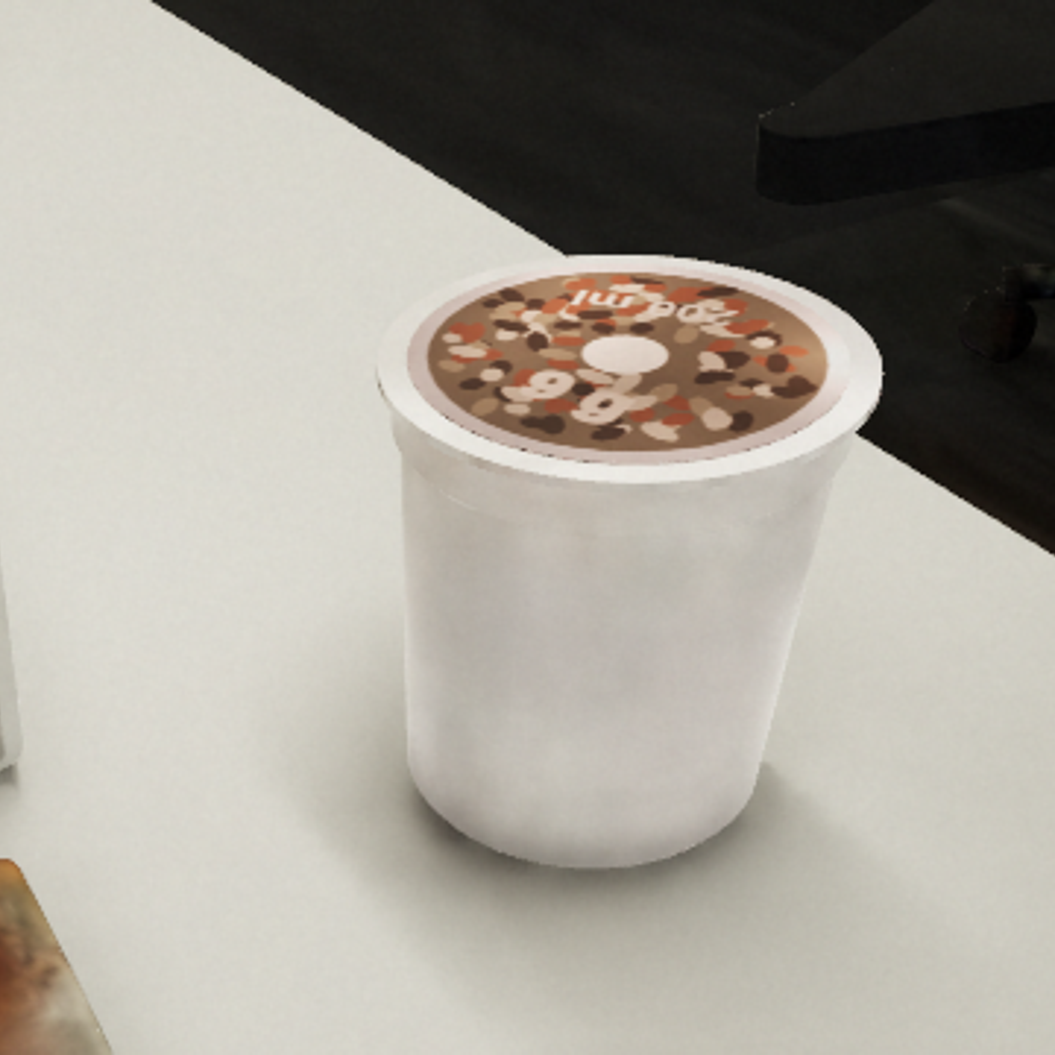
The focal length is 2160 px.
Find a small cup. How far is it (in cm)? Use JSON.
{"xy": [625, 426], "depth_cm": 19.0}
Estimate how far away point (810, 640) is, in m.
0.241
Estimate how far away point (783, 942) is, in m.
0.199
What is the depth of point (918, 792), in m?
0.217
